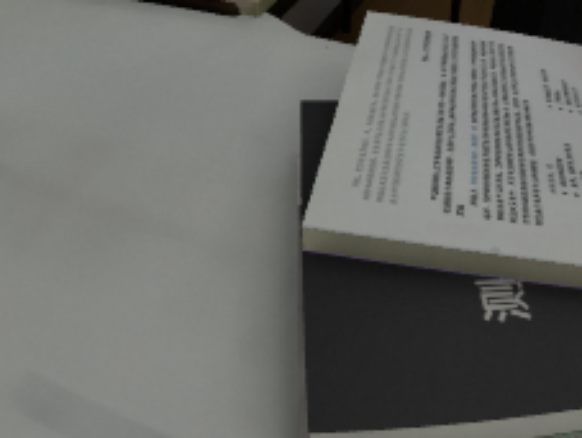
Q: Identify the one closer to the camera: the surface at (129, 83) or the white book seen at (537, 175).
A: The white book seen at (537, 175)
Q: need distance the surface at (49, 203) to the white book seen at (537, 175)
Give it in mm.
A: About 261 mm
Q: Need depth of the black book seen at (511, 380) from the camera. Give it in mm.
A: About 196 mm
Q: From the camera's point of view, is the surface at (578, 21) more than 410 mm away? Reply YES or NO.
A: YES
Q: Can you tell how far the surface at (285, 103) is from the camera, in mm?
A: About 377 mm
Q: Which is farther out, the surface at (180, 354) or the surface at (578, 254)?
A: The surface at (180, 354)
